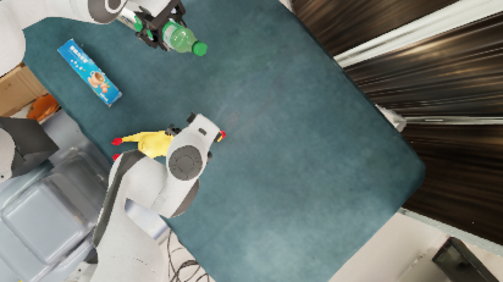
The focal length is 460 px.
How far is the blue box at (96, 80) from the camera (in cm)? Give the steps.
Real size ≈ 21.4 cm
Edge pixels: (64, 44), (115, 101)
Size in pixels = √((115 − 64)² + (101 − 44)²) = 76 px
Depth = focal length × real size / size in pixels = 460 × 21.4 / 76 = 129.5 cm
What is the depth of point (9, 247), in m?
1.337
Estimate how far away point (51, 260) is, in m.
1.253
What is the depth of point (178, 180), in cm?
91.7
